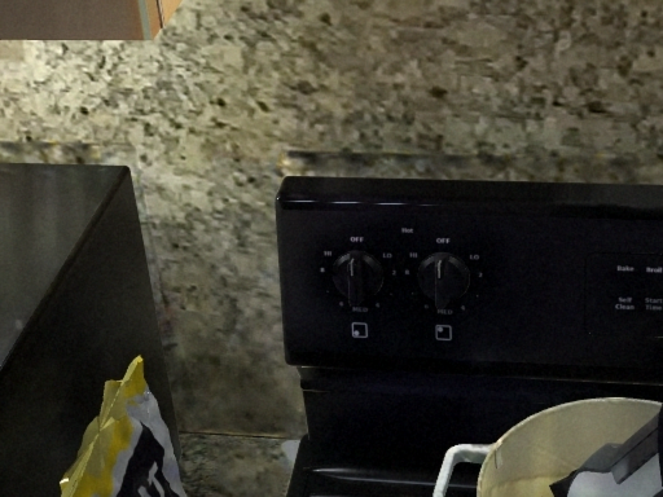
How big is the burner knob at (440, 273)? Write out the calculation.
Real span ≈ 4.4 cm
Opposite edges: (426, 257), (460, 297)
Span in pixels = √((460 - 426)² + (297 - 257)²) = 52 px
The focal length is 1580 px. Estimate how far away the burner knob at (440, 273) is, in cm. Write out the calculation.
Depth = focal length × real span / span in pixels = 1580 × 4.4 / 52 = 133.7 cm
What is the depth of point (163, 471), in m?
1.306
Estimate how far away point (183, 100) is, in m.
1.402
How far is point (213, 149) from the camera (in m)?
1.424
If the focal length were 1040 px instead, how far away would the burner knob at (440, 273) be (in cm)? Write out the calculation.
Depth = focal length × real span / span in pixels = 1040 × 4.4 / 52 = 88.0 cm
